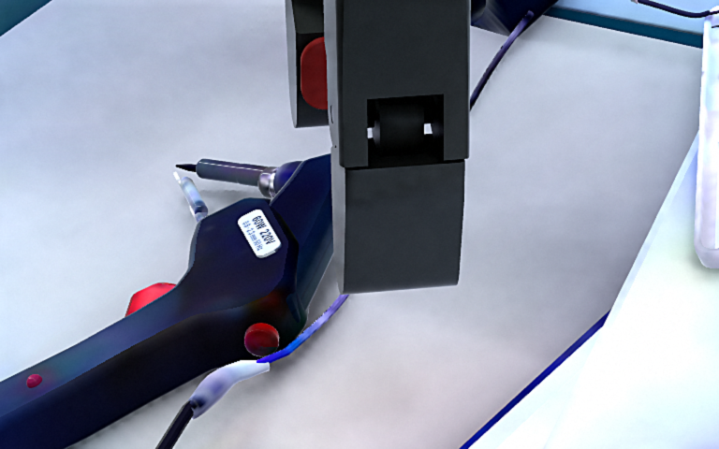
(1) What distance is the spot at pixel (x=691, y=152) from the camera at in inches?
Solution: Approximately 32.7 inches.
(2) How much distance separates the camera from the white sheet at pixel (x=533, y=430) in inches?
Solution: Approximately 28.7 inches.
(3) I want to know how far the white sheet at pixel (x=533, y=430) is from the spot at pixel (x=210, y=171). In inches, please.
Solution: Approximately 10.7 inches.
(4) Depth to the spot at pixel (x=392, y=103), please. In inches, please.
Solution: Approximately 26.2 inches.
